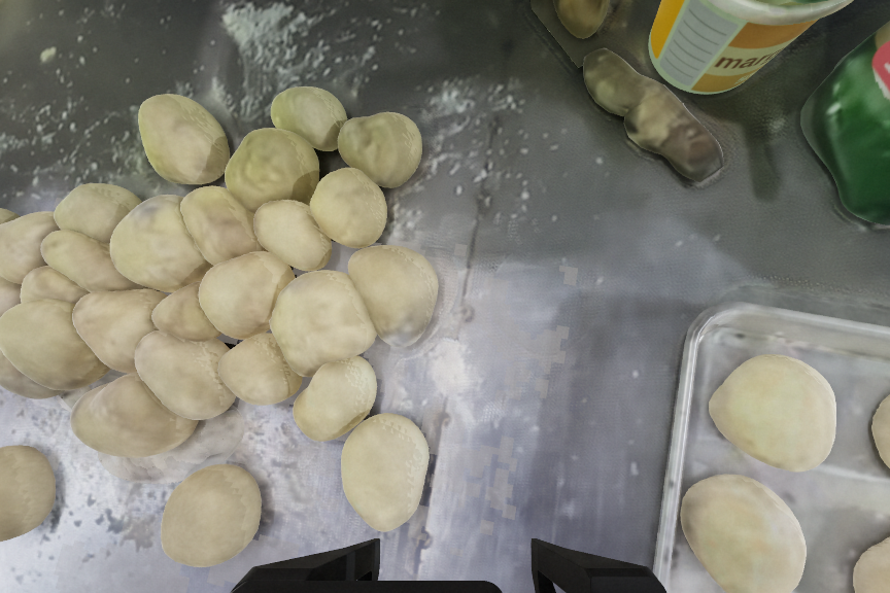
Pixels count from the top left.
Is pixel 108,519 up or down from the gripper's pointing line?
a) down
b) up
a) down
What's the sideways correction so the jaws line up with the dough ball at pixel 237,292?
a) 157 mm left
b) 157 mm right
a) 157 mm left
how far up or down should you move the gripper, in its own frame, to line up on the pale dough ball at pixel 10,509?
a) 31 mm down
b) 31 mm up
a) 31 mm down
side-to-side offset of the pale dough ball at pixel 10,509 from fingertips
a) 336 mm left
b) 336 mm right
a) 336 mm left
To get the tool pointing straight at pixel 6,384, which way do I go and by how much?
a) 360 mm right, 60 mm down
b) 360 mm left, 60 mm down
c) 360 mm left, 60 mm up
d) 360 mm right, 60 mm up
c) 360 mm left, 60 mm up
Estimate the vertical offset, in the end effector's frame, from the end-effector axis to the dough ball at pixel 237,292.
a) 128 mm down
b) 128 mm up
b) 128 mm up
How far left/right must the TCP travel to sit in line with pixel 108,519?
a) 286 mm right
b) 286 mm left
b) 286 mm left
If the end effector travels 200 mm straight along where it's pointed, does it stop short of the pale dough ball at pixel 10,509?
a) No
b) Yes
a) No
